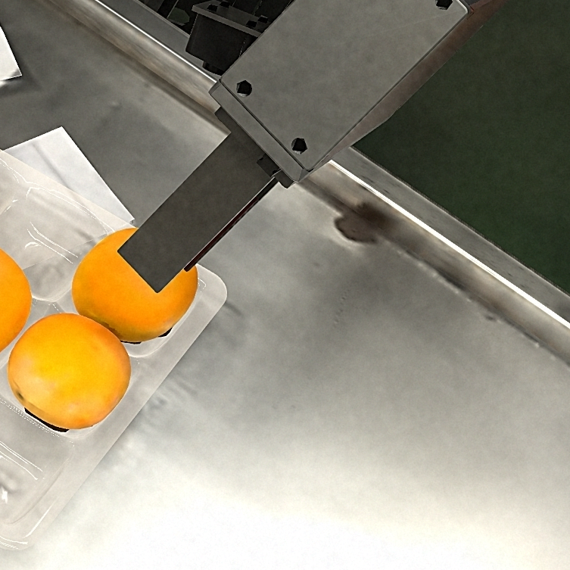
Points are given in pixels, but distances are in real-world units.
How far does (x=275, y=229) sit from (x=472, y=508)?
0.164 m

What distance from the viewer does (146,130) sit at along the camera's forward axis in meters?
0.870

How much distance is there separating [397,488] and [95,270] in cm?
15.8

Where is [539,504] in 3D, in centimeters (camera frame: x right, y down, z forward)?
(10.8, 9.3, 77.9)

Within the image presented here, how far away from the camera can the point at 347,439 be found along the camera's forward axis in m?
0.783

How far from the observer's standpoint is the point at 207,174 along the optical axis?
0.673 metres

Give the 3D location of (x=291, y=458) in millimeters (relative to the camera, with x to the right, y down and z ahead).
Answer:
(3, 74, 773)

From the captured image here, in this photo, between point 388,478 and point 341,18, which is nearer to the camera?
point 341,18

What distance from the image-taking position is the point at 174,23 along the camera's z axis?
1687 mm

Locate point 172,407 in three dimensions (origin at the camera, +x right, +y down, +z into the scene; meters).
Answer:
(-0.048, 0.052, 0.779)

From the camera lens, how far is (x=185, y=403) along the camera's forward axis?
0.781 metres

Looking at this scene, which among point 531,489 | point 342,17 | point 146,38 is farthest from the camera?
point 146,38

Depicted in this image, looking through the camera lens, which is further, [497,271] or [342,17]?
[497,271]

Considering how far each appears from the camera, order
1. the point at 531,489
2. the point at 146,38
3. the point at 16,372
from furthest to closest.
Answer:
the point at 146,38, the point at 531,489, the point at 16,372

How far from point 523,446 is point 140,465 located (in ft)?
0.552

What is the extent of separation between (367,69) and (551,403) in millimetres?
266

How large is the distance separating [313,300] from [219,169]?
16.6 cm

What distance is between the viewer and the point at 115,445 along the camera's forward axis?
76.3 cm

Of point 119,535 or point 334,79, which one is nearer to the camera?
point 334,79

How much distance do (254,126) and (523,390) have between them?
256 millimetres

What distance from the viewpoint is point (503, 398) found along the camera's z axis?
31.86 inches

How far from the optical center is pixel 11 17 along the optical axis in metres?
0.901

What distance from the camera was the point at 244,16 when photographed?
683mm
